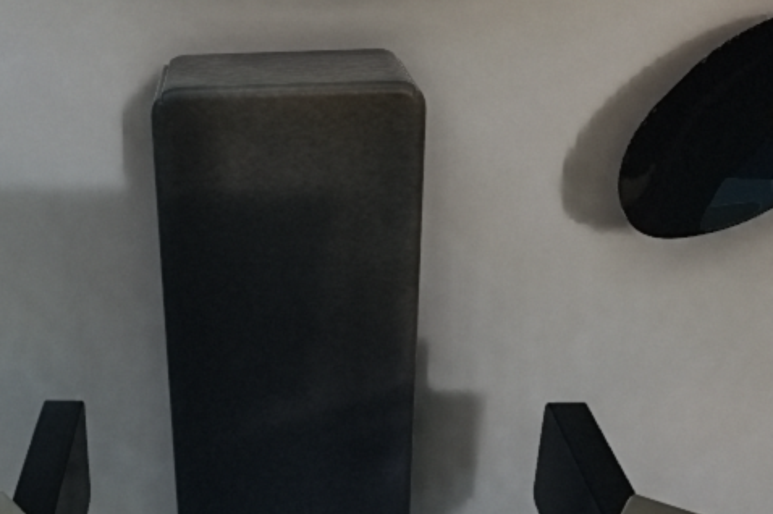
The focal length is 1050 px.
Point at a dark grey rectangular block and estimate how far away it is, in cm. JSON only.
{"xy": [285, 408], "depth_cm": 21.6}
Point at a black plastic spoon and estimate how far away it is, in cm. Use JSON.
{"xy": [697, 154], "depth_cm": 22.0}
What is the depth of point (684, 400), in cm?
25.2
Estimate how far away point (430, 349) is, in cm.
24.6
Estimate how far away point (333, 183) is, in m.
0.197
